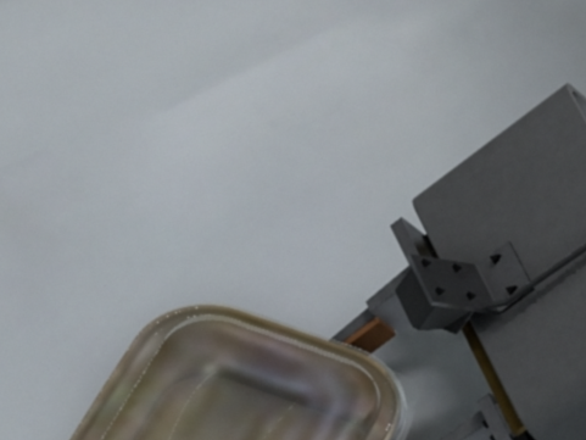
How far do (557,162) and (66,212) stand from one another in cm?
25.0

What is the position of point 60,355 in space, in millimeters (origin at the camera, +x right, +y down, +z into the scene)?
(-100, 58, 1843)

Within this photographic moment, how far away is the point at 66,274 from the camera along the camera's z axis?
73.76 inches

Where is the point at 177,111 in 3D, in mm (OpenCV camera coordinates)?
(-52, -49, 1939)

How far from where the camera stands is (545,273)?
1733 mm

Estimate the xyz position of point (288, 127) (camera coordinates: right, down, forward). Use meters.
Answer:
(-0.002, -0.042, 1.933)

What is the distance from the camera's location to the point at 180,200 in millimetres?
1903

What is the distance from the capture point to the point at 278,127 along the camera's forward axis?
193.3cm

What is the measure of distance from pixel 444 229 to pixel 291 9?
9.22 inches

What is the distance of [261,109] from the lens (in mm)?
1940

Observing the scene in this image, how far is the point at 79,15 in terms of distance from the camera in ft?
6.497

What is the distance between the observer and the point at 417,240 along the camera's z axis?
5.910 ft

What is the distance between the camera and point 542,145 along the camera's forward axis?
5.810ft

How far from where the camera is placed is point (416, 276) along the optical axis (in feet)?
5.707
